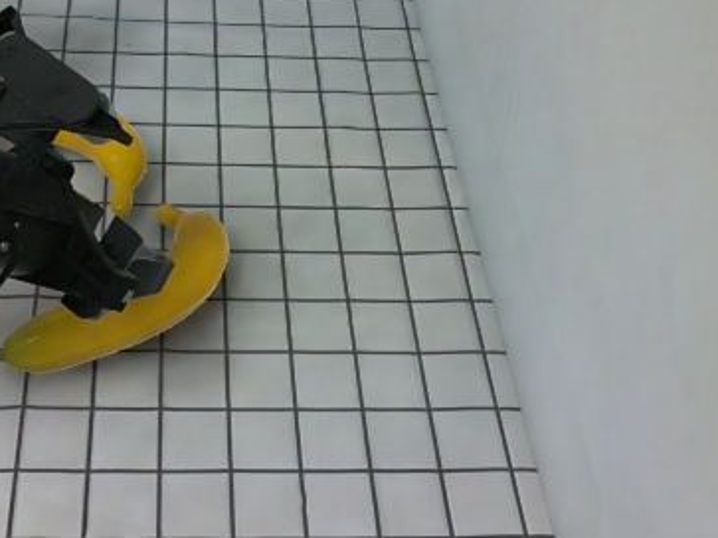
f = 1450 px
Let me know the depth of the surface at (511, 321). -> 89.0 cm
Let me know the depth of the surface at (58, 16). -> 114.4 cm
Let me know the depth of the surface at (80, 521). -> 76.9 cm
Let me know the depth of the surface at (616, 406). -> 69.3 cm
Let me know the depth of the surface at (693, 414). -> 59.6 cm
